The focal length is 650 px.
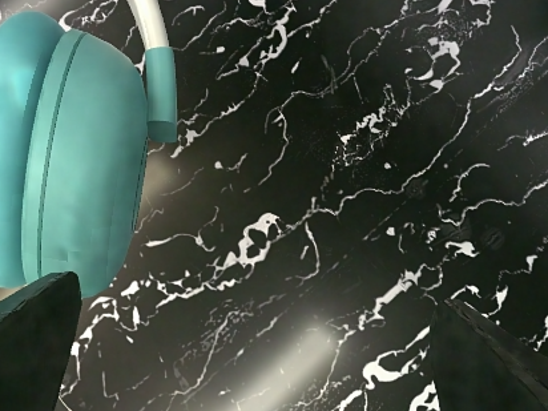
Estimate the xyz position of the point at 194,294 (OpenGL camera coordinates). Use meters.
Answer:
(-0.058, -0.065, -0.480)

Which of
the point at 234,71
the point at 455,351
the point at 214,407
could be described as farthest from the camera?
the point at 234,71

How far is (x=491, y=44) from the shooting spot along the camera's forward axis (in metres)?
0.500

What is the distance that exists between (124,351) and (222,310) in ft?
0.253

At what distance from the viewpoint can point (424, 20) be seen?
503mm

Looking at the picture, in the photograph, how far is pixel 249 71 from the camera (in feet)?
1.643

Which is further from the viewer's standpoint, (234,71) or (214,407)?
(234,71)

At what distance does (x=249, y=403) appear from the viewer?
18.51 inches

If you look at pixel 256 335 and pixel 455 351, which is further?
pixel 256 335

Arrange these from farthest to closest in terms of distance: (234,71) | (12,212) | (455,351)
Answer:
1. (234,71)
2. (12,212)
3. (455,351)

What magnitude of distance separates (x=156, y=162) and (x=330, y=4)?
184 millimetres

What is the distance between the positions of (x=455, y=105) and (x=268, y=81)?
5.68 inches

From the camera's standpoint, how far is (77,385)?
474mm

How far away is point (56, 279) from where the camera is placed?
0.462 feet

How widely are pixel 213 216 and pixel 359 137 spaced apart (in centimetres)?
12.5

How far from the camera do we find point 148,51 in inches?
8.01

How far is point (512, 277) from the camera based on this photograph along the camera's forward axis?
18.82 inches

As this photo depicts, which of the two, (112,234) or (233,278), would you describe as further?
(233,278)

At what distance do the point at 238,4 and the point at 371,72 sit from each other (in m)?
0.117

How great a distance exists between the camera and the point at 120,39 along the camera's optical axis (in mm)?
506

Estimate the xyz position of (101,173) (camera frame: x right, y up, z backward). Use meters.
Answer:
(-0.046, 0.009, -0.175)

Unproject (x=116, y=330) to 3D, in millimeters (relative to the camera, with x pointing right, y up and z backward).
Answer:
(-115, -91, -478)

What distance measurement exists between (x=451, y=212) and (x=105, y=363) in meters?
0.277
